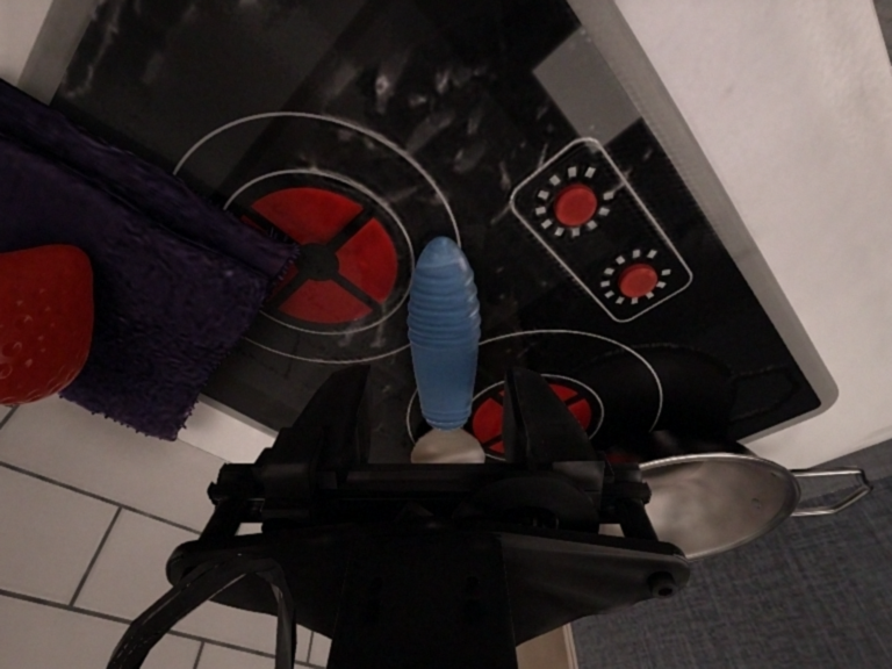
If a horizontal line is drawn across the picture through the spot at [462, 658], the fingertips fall above it.
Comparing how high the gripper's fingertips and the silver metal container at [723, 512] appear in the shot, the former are higher.
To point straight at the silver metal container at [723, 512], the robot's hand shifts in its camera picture down.
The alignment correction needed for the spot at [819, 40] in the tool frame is 9 centimeters right and 10 centimeters up.
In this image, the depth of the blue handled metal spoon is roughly 15 centimeters.
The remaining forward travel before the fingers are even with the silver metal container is 4 centimeters.
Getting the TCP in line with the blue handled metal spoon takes 0 centimeters right and 2 centimeters up.
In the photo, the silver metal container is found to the right of the gripper.
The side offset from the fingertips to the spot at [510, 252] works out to 2 centimeters right.
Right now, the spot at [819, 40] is 13 centimeters from the gripper tips.
